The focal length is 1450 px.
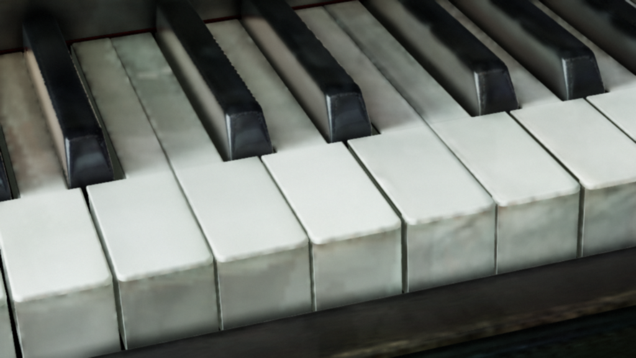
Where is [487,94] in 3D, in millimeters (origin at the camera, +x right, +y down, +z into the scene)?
(47, -23, 398)

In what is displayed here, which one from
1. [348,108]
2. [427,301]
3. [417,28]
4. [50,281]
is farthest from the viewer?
[417,28]

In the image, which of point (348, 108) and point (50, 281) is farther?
point (348, 108)

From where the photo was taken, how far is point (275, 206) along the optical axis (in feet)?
1.172

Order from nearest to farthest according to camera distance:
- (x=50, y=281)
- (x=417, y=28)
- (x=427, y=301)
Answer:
1. (x=50, y=281)
2. (x=427, y=301)
3. (x=417, y=28)

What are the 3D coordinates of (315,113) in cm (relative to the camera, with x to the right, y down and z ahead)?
(-0.1, -1.8, 40.0)

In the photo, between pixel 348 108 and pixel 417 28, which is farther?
pixel 417 28

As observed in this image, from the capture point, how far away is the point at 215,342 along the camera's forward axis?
1.120 feet

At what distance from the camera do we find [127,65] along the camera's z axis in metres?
0.440

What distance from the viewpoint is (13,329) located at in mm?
381

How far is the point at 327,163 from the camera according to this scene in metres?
0.377

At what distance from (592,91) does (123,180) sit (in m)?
0.133

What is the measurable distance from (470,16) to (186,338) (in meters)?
0.172

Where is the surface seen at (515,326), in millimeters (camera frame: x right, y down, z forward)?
(47, 35, 346)

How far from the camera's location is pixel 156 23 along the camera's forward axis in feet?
1.520

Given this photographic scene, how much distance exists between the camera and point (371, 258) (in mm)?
351

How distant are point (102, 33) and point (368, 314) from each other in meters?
0.158

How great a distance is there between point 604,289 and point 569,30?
0.119 m

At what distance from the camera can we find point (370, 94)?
16.29 inches

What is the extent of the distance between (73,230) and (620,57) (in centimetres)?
17.4

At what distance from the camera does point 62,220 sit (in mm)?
356

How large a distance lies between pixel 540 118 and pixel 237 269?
103 millimetres
